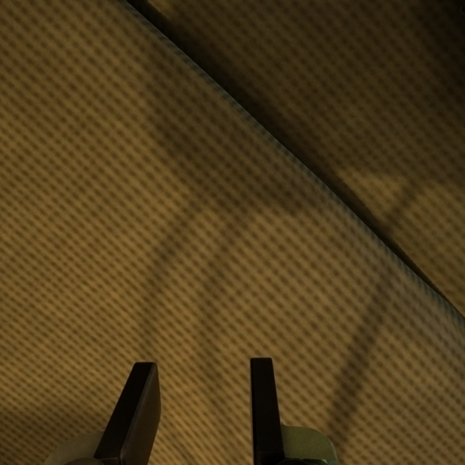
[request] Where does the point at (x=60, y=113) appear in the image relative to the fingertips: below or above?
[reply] Above
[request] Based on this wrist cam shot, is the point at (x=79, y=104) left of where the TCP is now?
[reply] Yes
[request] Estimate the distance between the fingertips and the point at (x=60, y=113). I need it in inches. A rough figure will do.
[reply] 6 in
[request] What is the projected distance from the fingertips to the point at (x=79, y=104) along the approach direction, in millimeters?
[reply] 99 mm
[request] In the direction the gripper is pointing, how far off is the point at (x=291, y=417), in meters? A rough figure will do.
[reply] 0.07 m
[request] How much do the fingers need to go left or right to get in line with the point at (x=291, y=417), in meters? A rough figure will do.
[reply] Right: 0.04 m
